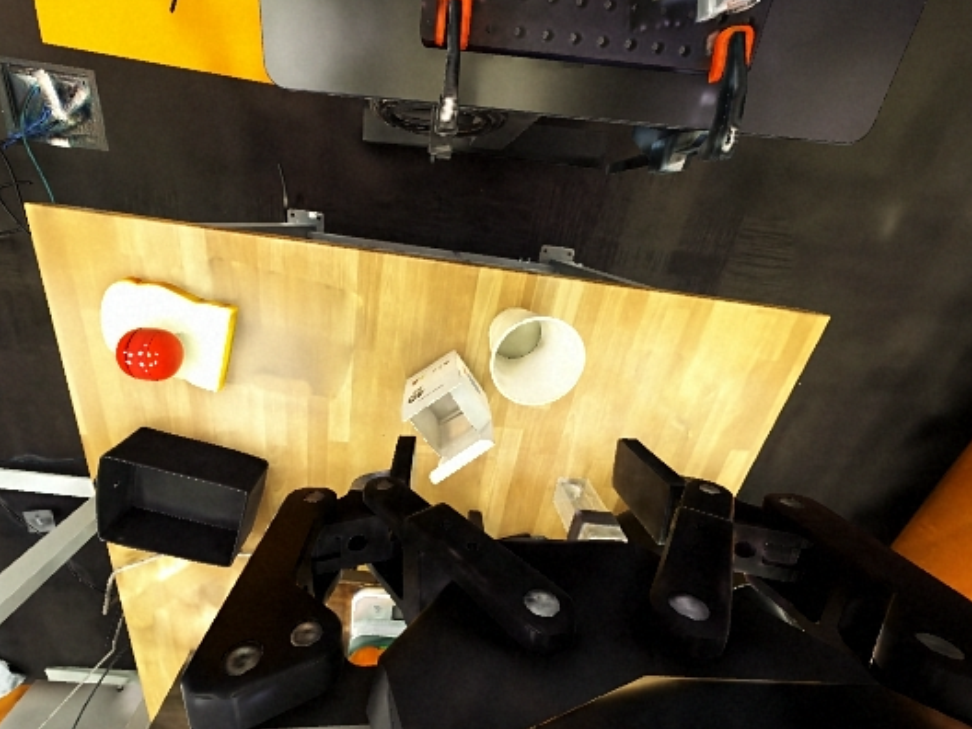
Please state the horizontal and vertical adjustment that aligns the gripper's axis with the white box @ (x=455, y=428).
left 1.2 cm; down 10.6 cm

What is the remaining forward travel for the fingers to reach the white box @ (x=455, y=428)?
28.5 cm

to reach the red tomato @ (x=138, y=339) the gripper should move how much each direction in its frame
left 33.4 cm; up 0.7 cm; forward 23.7 cm

